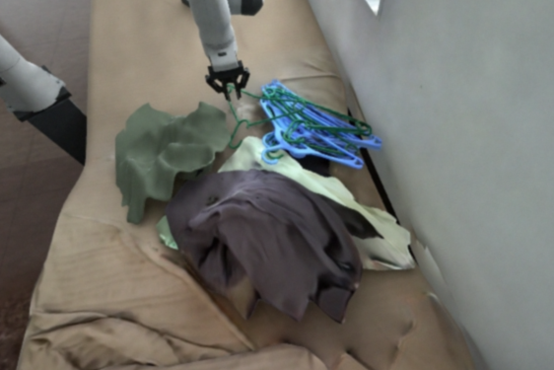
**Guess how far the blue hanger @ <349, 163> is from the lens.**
31.8in

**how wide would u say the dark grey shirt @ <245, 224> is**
12.8in

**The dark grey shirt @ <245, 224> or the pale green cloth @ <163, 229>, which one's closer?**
The dark grey shirt

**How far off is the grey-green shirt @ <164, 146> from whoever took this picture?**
35.5in

